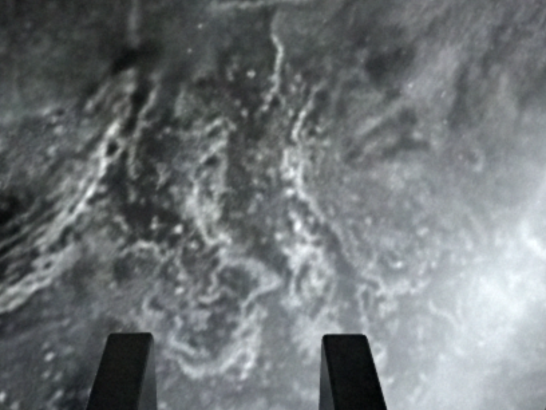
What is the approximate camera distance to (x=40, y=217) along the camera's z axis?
227mm

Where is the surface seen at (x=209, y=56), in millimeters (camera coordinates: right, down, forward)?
(-23, -54, 258)

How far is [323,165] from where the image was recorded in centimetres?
26.1

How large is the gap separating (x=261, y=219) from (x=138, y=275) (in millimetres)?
47

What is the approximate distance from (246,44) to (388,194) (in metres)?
0.076

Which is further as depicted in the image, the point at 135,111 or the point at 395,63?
the point at 395,63

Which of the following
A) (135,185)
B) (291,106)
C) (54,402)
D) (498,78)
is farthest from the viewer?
(498,78)

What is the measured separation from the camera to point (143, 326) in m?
0.228

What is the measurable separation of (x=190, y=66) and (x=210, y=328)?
3.66 inches

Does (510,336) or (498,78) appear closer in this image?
(510,336)

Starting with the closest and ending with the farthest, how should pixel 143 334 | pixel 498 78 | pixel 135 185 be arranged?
pixel 143 334 → pixel 135 185 → pixel 498 78

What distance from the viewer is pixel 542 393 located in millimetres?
265

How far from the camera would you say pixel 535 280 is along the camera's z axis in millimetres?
276

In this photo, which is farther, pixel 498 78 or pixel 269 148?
pixel 498 78

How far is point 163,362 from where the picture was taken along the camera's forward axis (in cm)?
22.8

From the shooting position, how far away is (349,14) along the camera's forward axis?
11.02 inches

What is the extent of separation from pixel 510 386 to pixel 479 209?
0.065 metres

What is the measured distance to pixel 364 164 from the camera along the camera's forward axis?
26.6 cm

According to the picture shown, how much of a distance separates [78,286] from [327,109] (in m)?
0.111

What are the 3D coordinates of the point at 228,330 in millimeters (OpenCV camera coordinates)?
(-15, 41, 236)

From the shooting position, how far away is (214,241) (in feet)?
0.794

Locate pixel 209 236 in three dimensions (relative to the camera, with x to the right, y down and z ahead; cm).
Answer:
(-2.2, 1.1, 24.2)
